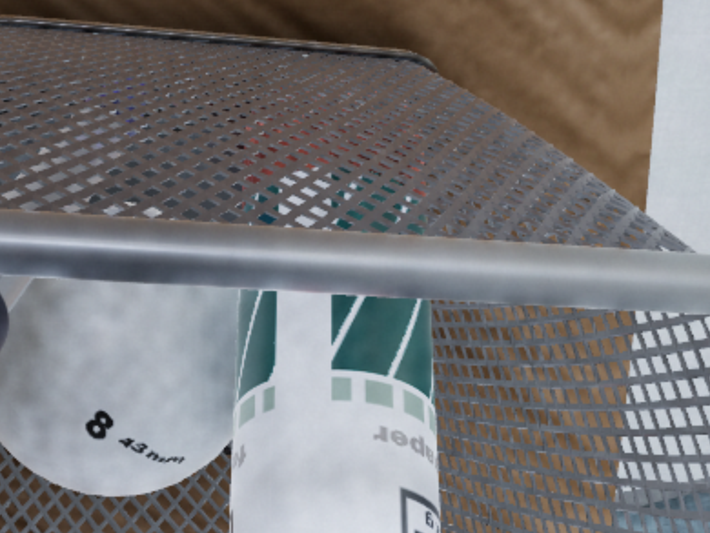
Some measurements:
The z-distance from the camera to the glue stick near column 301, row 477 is 17.2 cm.
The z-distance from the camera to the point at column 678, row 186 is 63.2 cm.
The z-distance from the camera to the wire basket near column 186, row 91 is 17.1 cm.
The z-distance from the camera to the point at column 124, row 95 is 16.3 cm.
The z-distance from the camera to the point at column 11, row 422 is 19.5 cm.
